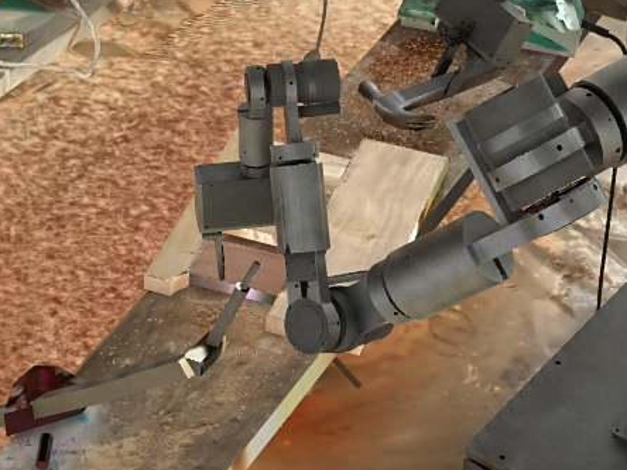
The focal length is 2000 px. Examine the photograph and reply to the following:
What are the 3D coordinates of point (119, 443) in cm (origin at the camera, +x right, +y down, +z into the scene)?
(-26.7, 28.8, 277.2)

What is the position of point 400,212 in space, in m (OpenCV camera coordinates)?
(0.136, -0.035, 3.136)

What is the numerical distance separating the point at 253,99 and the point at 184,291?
0.522 metres

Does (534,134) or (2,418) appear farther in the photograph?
(2,418)

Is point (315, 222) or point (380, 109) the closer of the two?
point (315, 222)

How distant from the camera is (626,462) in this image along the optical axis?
3.153 meters

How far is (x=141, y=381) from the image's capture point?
247.1 cm

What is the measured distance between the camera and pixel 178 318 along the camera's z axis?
297.1 cm

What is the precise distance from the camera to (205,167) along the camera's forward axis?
2.687 metres

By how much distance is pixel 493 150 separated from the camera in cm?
239.3

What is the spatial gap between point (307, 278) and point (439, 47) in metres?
1.041

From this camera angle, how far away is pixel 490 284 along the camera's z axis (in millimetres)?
2489

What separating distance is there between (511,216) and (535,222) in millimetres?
72

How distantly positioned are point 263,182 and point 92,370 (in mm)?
418

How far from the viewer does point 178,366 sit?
7.836ft

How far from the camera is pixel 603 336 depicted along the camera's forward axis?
337.5 centimetres
